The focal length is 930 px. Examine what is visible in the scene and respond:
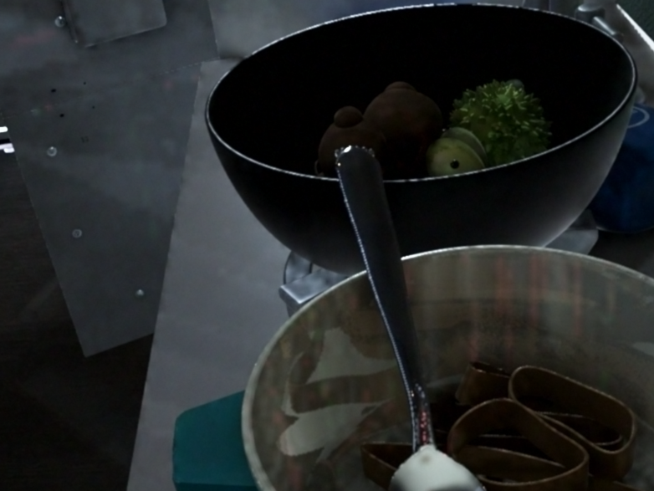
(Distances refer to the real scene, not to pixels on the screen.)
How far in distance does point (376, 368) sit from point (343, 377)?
13 mm

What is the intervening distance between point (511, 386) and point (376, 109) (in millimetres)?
159

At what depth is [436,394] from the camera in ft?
1.003

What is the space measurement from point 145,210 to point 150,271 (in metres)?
0.075

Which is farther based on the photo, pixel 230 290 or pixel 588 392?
pixel 230 290

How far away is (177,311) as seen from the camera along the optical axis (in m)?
0.423

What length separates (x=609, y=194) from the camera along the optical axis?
413 millimetres

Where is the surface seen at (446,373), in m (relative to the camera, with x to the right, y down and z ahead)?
(0.039, 0.041, 0.303)

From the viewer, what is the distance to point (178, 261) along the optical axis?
0.459m

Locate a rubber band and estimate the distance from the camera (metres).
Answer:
(605, 462), 0.256 metres

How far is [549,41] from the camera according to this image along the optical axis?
1.386ft

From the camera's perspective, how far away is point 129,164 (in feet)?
3.124

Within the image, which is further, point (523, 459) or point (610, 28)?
point (610, 28)

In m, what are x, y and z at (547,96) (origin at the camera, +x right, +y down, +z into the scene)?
(0.100, -0.068, 0.427)

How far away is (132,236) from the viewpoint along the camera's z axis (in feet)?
3.254

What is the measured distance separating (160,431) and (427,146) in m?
0.162

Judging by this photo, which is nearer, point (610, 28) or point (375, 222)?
point (375, 222)

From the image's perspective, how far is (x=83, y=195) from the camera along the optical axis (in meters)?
0.947
